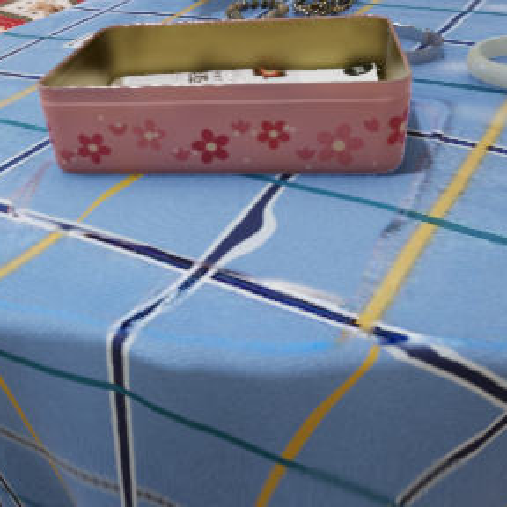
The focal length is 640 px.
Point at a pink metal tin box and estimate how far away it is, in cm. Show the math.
Location: (282, 134)
Edge pixels: (38, 94), (411, 94)
Size in pixels = 411 − 38 = 373 px
Actual size ≈ 19.6 cm
Depth = focal length × actual size / size in pixels = 640 × 19.6 / 373 = 33.6 cm
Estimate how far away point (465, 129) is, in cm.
38.0
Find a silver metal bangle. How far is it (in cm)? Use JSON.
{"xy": [411, 34], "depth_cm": 50.0}
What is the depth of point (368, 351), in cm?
25.1
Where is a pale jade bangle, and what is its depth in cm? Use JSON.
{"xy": [488, 50], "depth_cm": 45.5}
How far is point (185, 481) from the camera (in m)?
0.333
